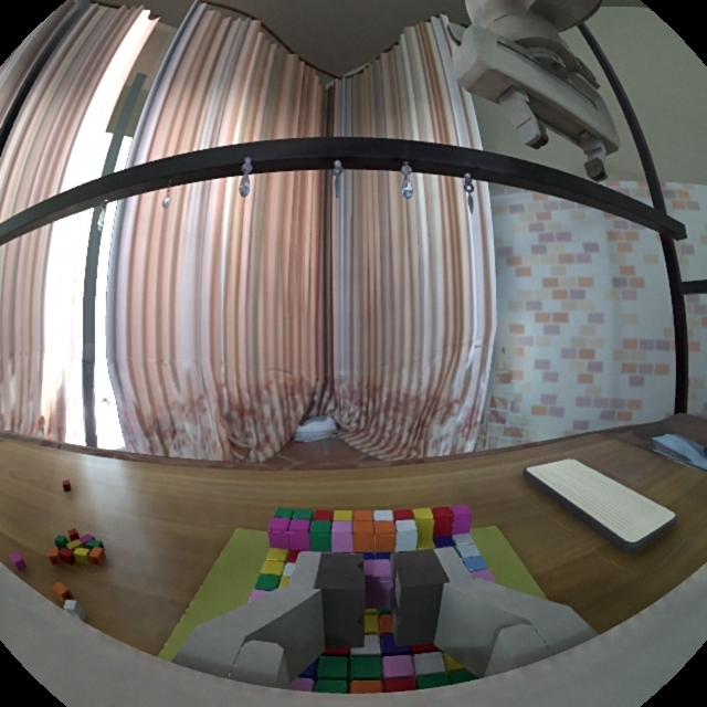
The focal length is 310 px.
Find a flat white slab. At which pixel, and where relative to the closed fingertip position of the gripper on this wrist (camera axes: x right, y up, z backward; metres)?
(615, 516), offset (0.193, -0.069, -0.091)

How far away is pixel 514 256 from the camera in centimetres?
133.8

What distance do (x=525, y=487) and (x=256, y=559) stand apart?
24.0cm

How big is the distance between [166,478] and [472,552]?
11.59 inches

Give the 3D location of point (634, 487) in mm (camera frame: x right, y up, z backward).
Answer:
(272, -130, -196)

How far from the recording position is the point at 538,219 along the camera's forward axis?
1240mm

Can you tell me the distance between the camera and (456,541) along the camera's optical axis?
10.3 cm

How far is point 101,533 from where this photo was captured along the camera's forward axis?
153 mm

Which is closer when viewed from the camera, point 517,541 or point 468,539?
point 468,539

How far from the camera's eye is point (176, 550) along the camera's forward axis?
0.16 m

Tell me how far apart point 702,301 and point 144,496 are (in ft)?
6.12

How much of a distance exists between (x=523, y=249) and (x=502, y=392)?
0.71 m

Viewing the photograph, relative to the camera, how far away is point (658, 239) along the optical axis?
87.0cm

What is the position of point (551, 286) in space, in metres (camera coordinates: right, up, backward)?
(0.924, 0.312, -1.238)

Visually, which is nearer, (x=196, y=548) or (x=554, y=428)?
(x=196, y=548)

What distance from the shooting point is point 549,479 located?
23.7 centimetres

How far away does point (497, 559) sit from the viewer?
0.15 meters
